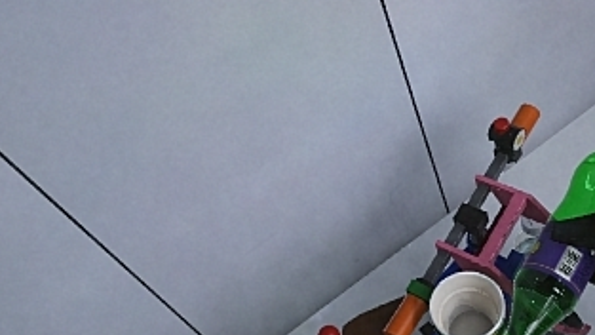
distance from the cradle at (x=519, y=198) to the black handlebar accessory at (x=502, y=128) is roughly 80 mm
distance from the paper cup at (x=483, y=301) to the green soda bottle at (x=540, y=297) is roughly 95 mm
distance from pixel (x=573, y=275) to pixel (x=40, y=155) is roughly 516 mm
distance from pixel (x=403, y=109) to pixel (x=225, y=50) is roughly 297 mm
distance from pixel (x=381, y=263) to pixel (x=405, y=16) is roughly 453 mm
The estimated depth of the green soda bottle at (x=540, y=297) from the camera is 700 mm.
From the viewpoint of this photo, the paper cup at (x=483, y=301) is 787 mm away.
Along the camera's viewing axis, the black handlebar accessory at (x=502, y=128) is 826 mm out.
